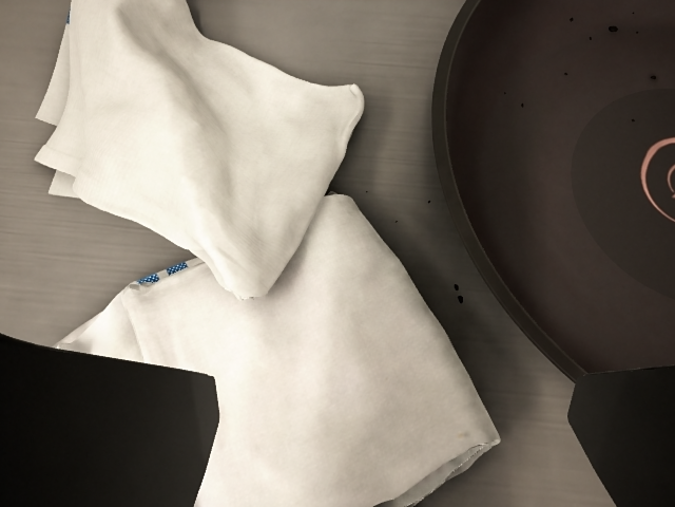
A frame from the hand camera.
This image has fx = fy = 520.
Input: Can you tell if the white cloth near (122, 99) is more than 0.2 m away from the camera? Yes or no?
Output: Yes
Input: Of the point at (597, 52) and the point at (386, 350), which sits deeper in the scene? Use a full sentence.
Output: From the camera's viewpoint, the farther of the point at (597, 52) and the point at (386, 350) is the point at (597, 52).
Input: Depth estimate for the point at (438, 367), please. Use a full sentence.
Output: The point at (438, 367) has a depth from the camera of 0.234 m.
